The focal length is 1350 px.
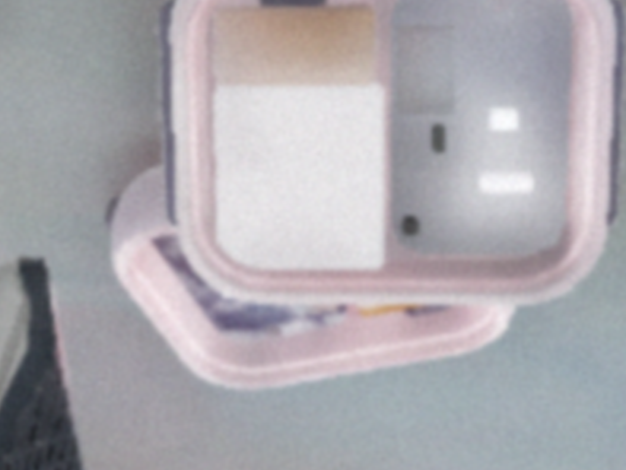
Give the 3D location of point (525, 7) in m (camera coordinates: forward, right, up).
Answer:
(0.138, 0.022, 0.023)

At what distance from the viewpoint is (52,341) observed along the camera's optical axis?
0.112 m

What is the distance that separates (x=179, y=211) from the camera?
140mm

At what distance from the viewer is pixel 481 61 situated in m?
0.140

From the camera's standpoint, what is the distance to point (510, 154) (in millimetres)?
142

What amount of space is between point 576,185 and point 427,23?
0.92 inches

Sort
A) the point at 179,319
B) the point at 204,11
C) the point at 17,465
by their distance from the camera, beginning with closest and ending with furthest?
the point at 17,465
the point at 204,11
the point at 179,319

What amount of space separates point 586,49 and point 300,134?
3.1 cm

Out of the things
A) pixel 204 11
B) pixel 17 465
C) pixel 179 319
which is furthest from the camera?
pixel 179 319

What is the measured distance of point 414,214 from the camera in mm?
145

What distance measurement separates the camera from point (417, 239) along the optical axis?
14.6 centimetres

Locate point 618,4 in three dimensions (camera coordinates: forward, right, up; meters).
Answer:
(0.140, 0.032, 0.024)

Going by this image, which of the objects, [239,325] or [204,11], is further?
[239,325]

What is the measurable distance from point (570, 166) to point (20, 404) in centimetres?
6.6

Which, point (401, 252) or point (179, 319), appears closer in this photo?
point (401, 252)

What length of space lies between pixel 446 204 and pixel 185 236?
28mm

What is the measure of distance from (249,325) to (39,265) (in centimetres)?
6.7

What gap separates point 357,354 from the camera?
0.181 metres

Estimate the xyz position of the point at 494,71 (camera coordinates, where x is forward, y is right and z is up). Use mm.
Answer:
(140, 19, 17)

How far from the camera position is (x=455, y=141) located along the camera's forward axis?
0.142m

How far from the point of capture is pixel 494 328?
17.3cm
